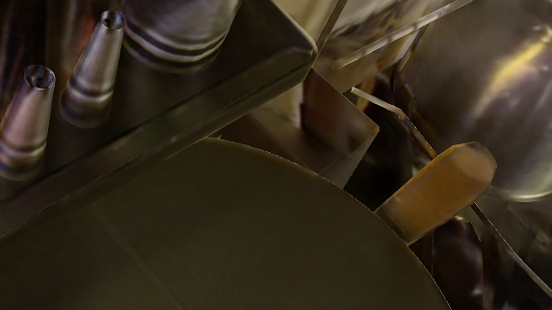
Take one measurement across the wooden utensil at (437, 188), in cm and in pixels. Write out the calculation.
Physical size ≈ 3.4 cm
Edge pixels: (421, 169), (458, 213)
Size in the image = √((458 − 421)² + (213 − 169)²) = 57 px
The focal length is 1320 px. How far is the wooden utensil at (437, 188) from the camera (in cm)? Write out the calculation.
Depth = focal length × physical size ÷ size in the image = 1320 × 3.4 ÷ 57 = 78.7 cm
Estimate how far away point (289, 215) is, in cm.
77.1
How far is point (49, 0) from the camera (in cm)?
57.9
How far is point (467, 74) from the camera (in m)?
1.00
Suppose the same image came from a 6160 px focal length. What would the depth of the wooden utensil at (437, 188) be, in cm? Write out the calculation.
Depth = focal length × physical size ÷ size in the image = 6160 × 3.4 ÷ 57 = 367.4 cm
